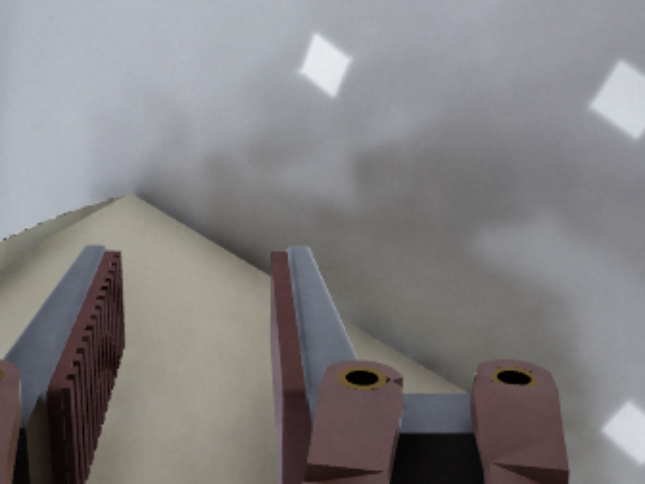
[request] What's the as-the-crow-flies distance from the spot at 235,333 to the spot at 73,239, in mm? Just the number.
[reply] 53
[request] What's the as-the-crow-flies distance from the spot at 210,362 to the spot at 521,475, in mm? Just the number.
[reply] 108
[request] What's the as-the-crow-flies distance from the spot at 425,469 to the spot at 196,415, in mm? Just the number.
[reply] 78
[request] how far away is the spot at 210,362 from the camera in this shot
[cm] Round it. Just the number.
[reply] 20
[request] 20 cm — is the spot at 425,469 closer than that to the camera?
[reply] Yes
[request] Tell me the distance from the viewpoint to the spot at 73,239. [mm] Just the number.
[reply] 230
